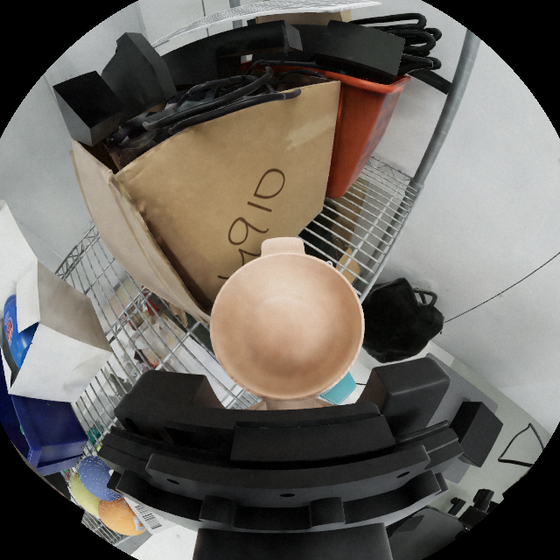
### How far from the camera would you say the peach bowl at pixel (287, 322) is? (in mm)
208 millimeters.

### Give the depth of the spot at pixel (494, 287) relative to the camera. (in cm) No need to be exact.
44 centimeters.

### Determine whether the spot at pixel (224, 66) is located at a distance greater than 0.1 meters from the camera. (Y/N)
Y.

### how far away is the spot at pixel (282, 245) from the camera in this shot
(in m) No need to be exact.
0.19 meters.

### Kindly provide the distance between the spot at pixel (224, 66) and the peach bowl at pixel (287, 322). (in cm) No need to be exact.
33 centimeters.

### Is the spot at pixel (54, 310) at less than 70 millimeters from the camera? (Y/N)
N.

